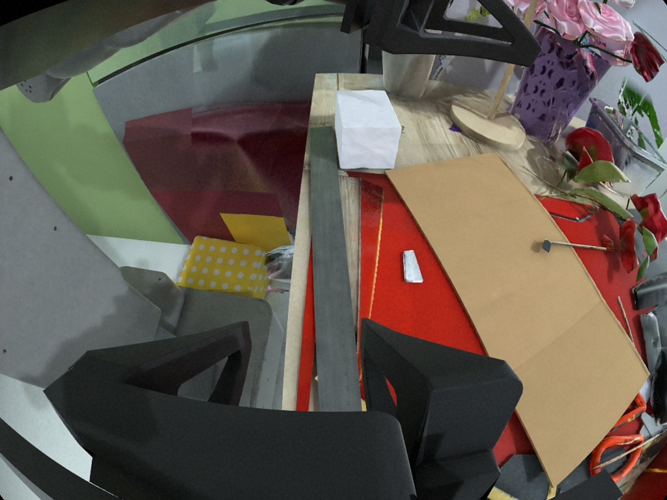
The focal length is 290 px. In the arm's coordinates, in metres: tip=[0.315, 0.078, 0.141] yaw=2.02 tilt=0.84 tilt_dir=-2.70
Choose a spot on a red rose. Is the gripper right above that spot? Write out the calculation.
Red rose: at (626, 244)
Where the gripper would land: (315, 364)
Offset right in the picture: about 0.355 m
Offset up in the picture: about 0.082 m
Picture right, in the arm's axes = (cos(yaw), sin(yaw)) = (cos(2.02), sin(2.02)) = (-0.434, 0.901)
Picture up, in the arm's axes = (-sin(yaw), cos(yaw)) = (-0.901, -0.434)
Move = offset right * picture right + offset up * picture up = 0.355 * (-0.434, 0.901) + 0.082 * (-0.901, -0.434) = (-0.228, 0.284) m
Goal = tip + move = (0.315, 0.078) + (-0.228, 0.284) = (0.087, 0.362) m
Length of the move = sqrt((-0.228)^2 + 0.284^2) = 0.364 m
Lined up (within 0.02 m)? 0.364 >= 0.02, so no
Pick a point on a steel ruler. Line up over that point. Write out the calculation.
Steel ruler: at (331, 340)
Where the gripper would land: (315, 364)
Offset right in the picture: about 0.011 m
Offset up in the picture: about 0.017 m
Picture right, in the arm's axes = (cos(yaw), sin(yaw)) = (cos(2.02), sin(2.02)) = (-0.434, 0.901)
Picture up, in the arm's axes = (-sin(yaw), cos(yaw)) = (-0.901, -0.434)
Move = offset right * picture right + offset up * picture up = 0.011 * (-0.434, 0.901) + 0.017 * (-0.901, -0.434) = (-0.020, 0.003) m
Goal = tip + move = (0.315, 0.078) + (-0.020, 0.003) = (0.295, 0.081) m
Length of the move = sqrt((-0.020)^2 + 0.003^2) = 0.02022 m
Already lined up (within 0.02 m)? 0.02022 >= 0.02, so no
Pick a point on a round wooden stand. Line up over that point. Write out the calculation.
Round wooden stand: at (493, 123)
Where the gripper would land: (315, 364)
Offset right in the picture: about 0.244 m
Offset up in the picture: about 0.302 m
Picture right, in the arm's axes = (cos(yaw), sin(yaw)) = (cos(2.02), sin(2.02)) = (-0.434, 0.901)
Picture up, in the arm's axes = (-sin(yaw), cos(yaw)) = (-0.901, -0.434)
Move = offset right * picture right + offset up * picture up = 0.244 * (-0.434, 0.901) + 0.302 * (-0.901, -0.434) = (-0.378, 0.089) m
Goal = tip + move = (0.315, 0.078) + (-0.378, 0.089) = (-0.063, 0.167) m
Length of the move = sqrt((-0.378)^2 + 0.089^2) = 0.388 m
Already lined up (within 0.02 m)? 0.388 >= 0.02, so no
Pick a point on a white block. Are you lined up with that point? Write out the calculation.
White block: at (363, 125)
Where the gripper would land: (315, 364)
Offset right in the picture: about 0.041 m
Offset up in the picture: about 0.196 m
Picture right, in the arm's axes = (cos(yaw), sin(yaw)) = (cos(2.02), sin(2.02)) = (-0.434, 0.901)
Picture up, in the arm's axes = (-sin(yaw), cos(yaw)) = (-0.901, -0.434)
Move = offset right * picture right + offset up * picture up = 0.041 * (-0.434, 0.901) + 0.196 * (-0.901, -0.434) = (-0.194, -0.048) m
Goal = tip + move = (0.315, 0.078) + (-0.194, -0.048) = (0.121, 0.030) m
Length of the move = sqrt((-0.194)^2 + (-0.048)^2) = 0.200 m
Lined up (within 0.02 m)? 0.200 >= 0.02, so no
